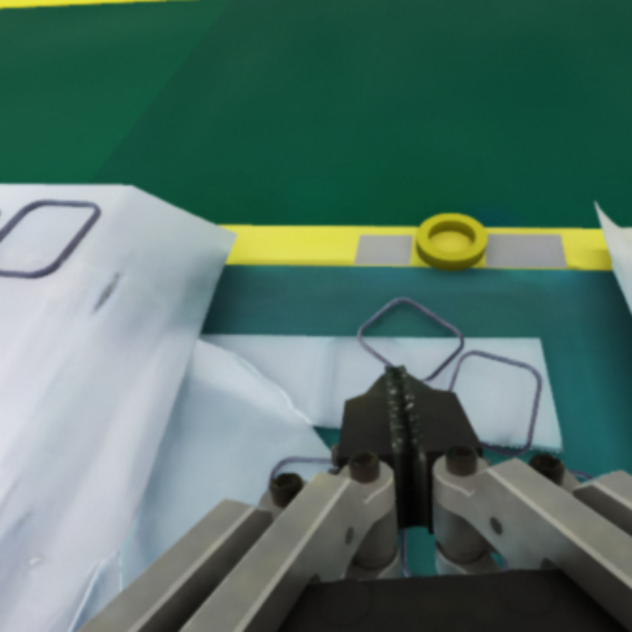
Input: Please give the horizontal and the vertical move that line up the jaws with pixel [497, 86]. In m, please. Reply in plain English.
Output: Centering the claw on pixel [497, 86] means moving it 0.095 metres right and 0.154 metres up.
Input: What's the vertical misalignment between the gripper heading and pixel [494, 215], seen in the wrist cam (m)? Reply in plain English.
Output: The gripper-frame vertical offset from the gripper line to pixel [494, 215] comes out to 0.055 metres up.
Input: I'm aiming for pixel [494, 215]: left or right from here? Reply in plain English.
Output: To bring the tool in line with pixel [494, 215], nudge it right.
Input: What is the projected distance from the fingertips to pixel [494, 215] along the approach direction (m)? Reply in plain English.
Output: The gripper's remaining advance to be level with pixel [494, 215] is 0.120 metres.
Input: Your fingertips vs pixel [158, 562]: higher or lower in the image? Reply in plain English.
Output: The fingertips are higher in the image.
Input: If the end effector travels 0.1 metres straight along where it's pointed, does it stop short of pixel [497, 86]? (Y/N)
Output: Y
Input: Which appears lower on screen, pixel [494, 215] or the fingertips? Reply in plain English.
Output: In the image, the fingertips appear lower than pixel [494, 215].
